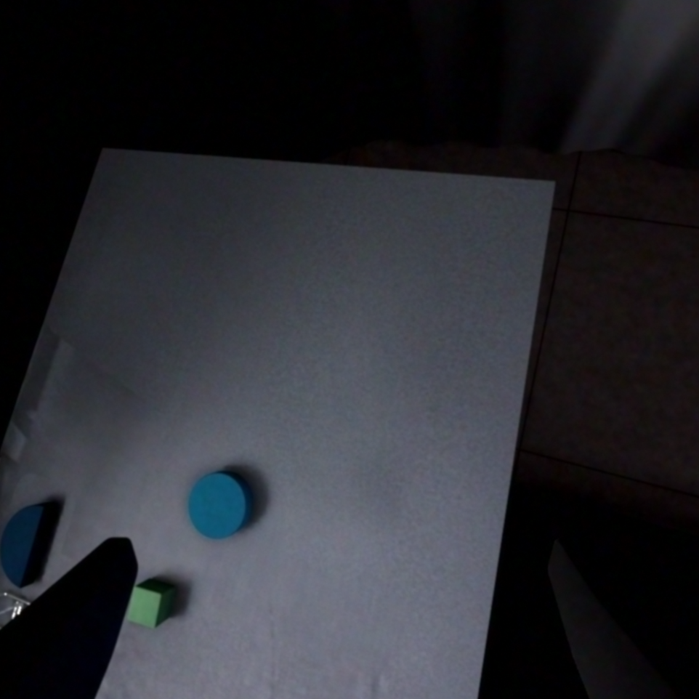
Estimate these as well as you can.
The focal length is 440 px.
The point at column 87, row 443 appears at a camera distance of 422 mm.
From where the picture was taken, the blue round disc near column 216, row 503 is about 370 mm away.
Between the point at column 485, row 451 and the blue round disc near column 216, row 503, the distance is 224 mm.
The depth at the point at column 485, row 451 is 348 mm.
From the viewpoint of this photo, the point at column 227, row 328 is 410 mm away.
The point at column 594, row 55 has a depth from the camera of 810 mm.
The point at column 542, row 93 is more remote from the camera than the point at column 169, row 244 by 516 mm.
